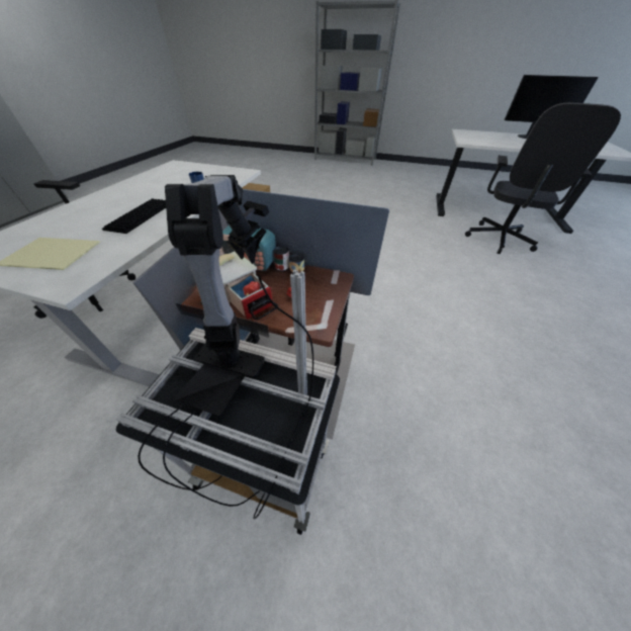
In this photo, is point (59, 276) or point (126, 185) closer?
point (59, 276)

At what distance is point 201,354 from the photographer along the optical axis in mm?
765

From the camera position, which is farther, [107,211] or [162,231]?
[107,211]

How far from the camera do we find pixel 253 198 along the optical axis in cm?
100.1

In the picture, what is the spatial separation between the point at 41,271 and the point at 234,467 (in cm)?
106.9

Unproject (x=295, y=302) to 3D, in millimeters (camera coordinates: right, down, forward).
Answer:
(-36, -23, 463)

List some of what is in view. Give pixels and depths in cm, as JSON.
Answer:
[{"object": "drawer", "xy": [250, 309], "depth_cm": 87.3}, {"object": "computer keyboard", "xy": [140, 212], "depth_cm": 129.3}]

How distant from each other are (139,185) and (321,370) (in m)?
1.728

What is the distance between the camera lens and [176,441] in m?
0.607

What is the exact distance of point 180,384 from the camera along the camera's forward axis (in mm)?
751

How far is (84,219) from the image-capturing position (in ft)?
4.177

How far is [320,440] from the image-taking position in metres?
0.649

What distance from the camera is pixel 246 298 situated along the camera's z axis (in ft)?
2.792

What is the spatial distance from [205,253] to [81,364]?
156.5 cm

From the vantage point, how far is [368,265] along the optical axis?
1.059 metres

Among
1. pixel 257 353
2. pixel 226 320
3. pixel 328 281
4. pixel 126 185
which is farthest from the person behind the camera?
pixel 126 185

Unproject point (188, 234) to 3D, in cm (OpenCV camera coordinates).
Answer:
(-25.4, -16.4, 51.1)

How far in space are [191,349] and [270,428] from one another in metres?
0.377
